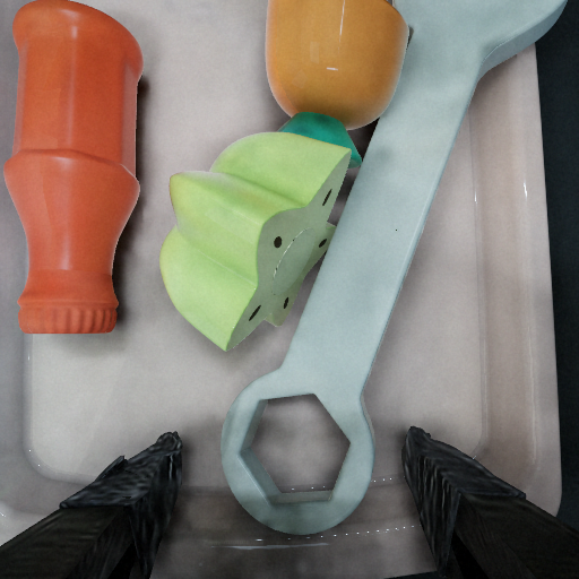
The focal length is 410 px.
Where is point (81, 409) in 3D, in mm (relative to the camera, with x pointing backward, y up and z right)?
(-111, -33, -56)

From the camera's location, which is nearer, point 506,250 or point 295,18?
point 295,18

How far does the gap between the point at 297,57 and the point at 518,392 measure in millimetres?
96

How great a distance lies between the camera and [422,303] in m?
0.113

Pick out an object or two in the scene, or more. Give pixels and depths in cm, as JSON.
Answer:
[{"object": "green toy food", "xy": [267, 214], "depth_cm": 6.9}, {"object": "toy bottle", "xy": [97, 78], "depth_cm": 9.4}, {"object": "grey toy wrench", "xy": [412, 163], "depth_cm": 10.0}]

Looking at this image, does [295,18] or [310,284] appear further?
[310,284]

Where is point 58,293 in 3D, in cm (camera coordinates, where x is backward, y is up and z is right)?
(-8.9, -0.1, -5.0)

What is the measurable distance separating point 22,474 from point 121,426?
27mm

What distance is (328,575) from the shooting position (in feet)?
0.321

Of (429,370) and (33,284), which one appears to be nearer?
(33,284)

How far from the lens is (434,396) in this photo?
0.111 metres

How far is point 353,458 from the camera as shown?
0.304 feet

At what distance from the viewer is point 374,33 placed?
87mm

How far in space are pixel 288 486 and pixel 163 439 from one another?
36mm

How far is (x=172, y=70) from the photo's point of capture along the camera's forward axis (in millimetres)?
118

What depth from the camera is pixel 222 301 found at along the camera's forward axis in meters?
0.082

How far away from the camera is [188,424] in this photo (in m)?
0.110

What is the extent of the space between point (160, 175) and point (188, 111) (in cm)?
2.0
